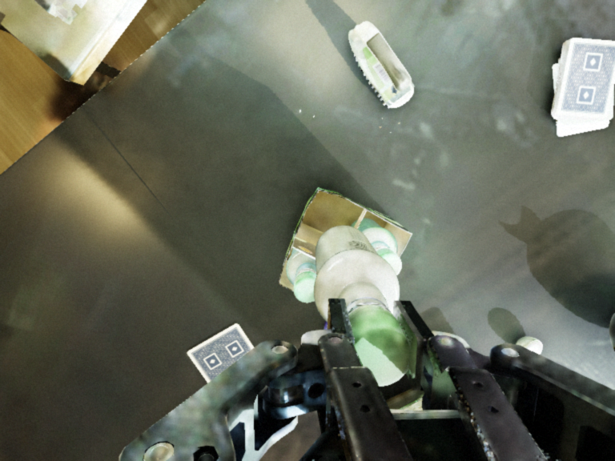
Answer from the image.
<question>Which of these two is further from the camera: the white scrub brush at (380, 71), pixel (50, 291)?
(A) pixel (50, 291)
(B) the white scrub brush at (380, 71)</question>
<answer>(A) pixel (50, 291)</answer>
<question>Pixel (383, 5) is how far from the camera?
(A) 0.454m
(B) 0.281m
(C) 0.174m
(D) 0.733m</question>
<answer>(A) 0.454m</answer>
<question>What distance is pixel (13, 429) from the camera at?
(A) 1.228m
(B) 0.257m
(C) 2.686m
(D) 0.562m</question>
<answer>(D) 0.562m</answer>
